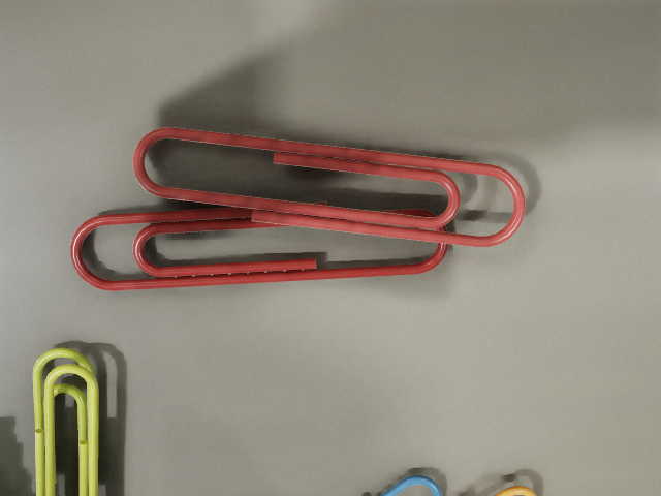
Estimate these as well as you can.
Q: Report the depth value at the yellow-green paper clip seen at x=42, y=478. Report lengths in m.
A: 0.110
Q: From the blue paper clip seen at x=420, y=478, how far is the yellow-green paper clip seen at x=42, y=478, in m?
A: 0.053
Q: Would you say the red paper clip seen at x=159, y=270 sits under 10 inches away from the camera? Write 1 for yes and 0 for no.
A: 1
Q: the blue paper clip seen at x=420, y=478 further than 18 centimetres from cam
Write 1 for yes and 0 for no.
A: 0
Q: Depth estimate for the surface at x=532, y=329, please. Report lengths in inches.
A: 4.3
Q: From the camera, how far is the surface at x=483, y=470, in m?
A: 0.115
